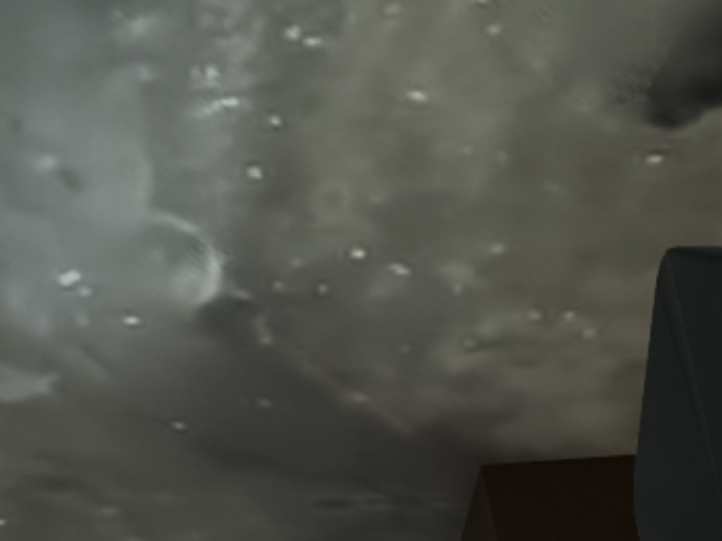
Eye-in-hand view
Prompt: What's the distance to the surface at (632, 48) from the camera position? [m] Digits only.
Response: 0.251

Prompt: What is the direct line distance between the surface at (632, 48) and the surface at (376, 478)? [m] Digits only.
Response: 0.094

Prompt: Which one is less deep in the scene, the surface at (376, 478) or the surface at (68, 82)?
Response: surface at (68, 82)

Prompt: Please give distance of the surface at (50, 328) from the surface at (442, 320). [m] Digits only.
Response: 0.065

Prompt: Tell me how far into the scene the surface at (195, 33) sits, measured from the camera. [m] Digits only.
Response: 0.241

Prompt: Find the distance between the surface at (442, 320) and the camera. [m] Digits only.
Response: 0.280

Prompt: What depth does the camera see the surface at (152, 369) at? [m] Digits only.
Response: 0.280

